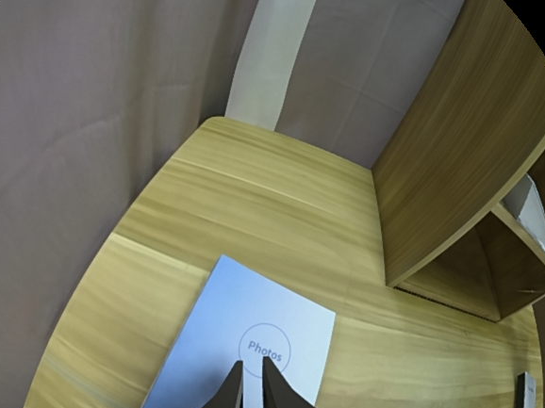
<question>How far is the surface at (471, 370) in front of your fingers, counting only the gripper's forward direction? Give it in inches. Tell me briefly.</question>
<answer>Still 2.4 inches.</answer>
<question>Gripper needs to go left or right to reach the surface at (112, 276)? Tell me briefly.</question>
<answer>That's left.</answer>
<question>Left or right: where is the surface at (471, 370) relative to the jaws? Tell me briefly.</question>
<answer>That's right.</answer>
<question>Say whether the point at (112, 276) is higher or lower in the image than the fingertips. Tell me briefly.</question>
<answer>In the image, the point at (112, 276) appears higher than the fingertips.</answer>
